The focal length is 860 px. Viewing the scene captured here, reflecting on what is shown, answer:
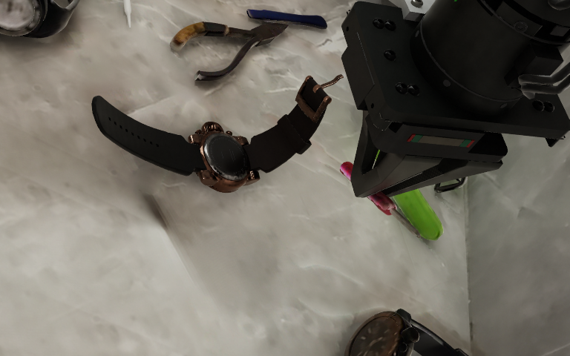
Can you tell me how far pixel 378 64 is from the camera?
369 millimetres

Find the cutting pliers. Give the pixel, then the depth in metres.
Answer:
(261, 35), 0.641 metres

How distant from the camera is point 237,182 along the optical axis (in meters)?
0.55

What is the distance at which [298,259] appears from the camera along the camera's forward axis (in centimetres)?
56.3

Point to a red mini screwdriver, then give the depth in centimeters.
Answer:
(378, 198), 44.7 centimeters

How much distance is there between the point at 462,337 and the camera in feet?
2.06

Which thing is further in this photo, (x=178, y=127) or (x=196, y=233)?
(x=178, y=127)

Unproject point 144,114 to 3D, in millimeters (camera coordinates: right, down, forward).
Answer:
(-89, -40, 542)

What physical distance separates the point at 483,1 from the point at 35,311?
0.865 ft

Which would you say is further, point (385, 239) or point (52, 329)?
point (385, 239)

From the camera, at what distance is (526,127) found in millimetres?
386

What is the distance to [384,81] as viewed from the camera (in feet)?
1.19

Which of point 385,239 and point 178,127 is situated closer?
point 178,127

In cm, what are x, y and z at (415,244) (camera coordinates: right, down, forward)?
(9.8, 5.0, 64.6)

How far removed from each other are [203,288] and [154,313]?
0.128ft

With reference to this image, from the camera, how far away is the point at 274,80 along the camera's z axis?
638 mm

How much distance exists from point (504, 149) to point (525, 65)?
0.219 ft

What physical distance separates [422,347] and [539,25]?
0.30 metres

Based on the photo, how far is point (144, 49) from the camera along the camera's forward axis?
0.57 metres

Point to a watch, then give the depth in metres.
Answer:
(223, 152), 0.549 metres
